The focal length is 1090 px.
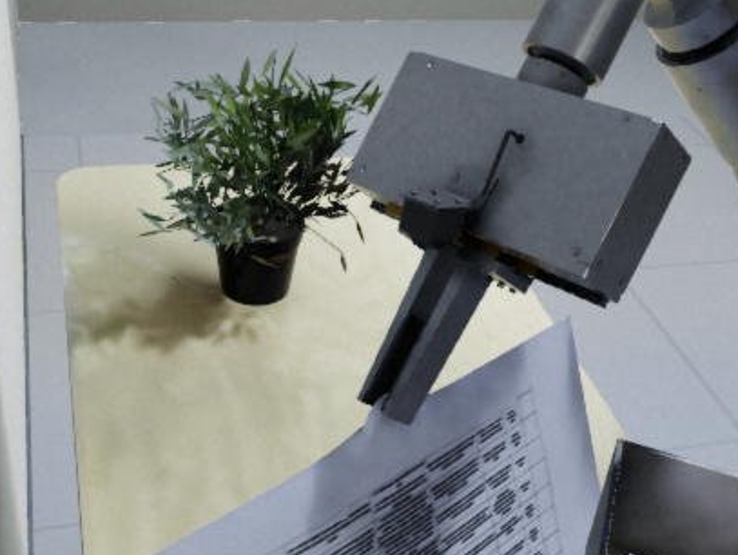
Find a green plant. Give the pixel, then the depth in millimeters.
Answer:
(245, 265), 986 millimeters

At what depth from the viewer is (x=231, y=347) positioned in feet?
3.17

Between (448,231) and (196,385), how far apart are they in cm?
43.8

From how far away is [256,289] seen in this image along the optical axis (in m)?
1.00

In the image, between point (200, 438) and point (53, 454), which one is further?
point (53, 454)

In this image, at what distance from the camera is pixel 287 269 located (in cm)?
100.8

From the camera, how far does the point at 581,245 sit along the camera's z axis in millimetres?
512

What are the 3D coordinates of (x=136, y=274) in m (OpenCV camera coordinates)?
(-0.223, -0.003, 1.046)

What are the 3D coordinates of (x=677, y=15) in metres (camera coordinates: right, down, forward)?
(0.182, -0.155, 0.645)

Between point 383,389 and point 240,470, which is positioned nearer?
point 383,389

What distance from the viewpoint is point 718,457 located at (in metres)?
2.05

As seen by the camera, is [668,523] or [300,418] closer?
[668,523]

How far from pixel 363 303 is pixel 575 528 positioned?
391mm

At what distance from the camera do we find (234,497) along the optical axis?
814mm

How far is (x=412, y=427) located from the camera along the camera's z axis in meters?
0.59

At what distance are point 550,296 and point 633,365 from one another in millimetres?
276

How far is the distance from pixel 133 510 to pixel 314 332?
264 millimetres

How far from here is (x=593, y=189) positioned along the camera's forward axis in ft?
1.70
